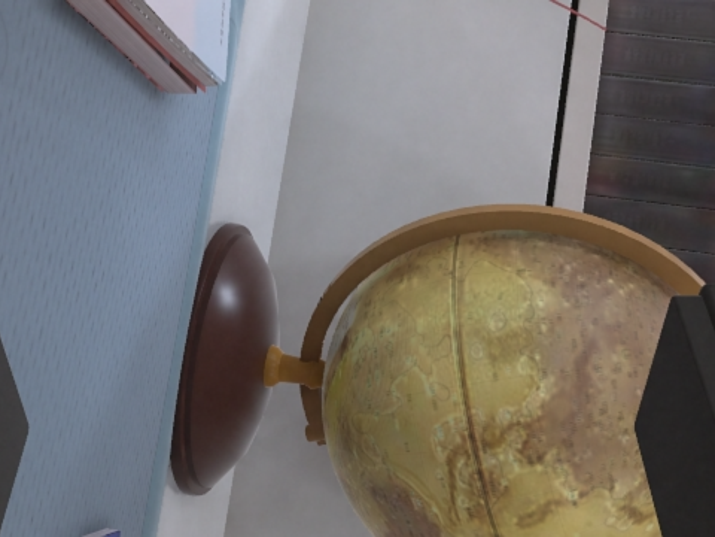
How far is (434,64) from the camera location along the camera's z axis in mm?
692

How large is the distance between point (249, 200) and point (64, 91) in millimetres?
284

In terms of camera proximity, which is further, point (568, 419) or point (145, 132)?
point (568, 419)

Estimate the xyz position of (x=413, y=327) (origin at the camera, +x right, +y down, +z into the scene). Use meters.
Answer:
(0.026, 0.027, 0.483)

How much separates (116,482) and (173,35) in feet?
0.616

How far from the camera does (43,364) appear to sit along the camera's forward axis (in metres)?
0.341

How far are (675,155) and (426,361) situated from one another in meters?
0.293

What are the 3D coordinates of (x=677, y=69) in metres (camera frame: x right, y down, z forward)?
(0.210, -0.130, 0.682)

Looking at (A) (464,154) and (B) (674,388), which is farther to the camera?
(A) (464,154)

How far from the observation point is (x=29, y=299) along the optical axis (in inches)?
12.72

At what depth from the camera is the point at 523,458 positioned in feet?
1.491

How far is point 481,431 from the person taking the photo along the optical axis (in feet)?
1.501

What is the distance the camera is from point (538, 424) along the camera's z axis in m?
0.453

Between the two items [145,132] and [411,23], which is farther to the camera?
[411,23]

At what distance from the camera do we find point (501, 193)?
67.6 cm

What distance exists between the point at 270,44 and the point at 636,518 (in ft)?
1.090

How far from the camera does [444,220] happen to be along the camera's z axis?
50.1 cm
